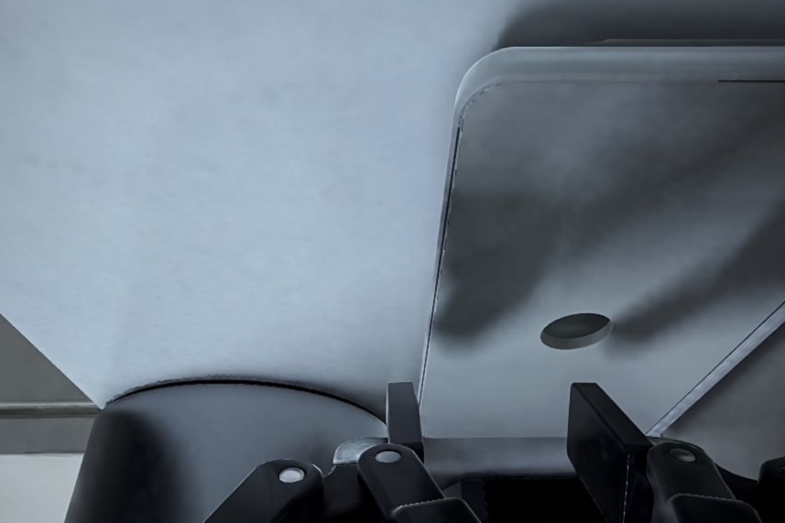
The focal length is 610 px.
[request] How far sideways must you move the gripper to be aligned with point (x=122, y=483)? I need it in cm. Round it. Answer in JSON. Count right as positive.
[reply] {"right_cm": -13}
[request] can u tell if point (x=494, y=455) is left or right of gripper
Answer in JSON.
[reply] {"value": "right"}
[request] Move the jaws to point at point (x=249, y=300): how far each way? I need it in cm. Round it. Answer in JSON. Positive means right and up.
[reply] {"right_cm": -7, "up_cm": 2}
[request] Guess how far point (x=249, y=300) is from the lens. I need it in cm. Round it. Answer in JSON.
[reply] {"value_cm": 20}
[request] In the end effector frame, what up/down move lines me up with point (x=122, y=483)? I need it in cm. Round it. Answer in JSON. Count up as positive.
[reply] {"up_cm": -5}
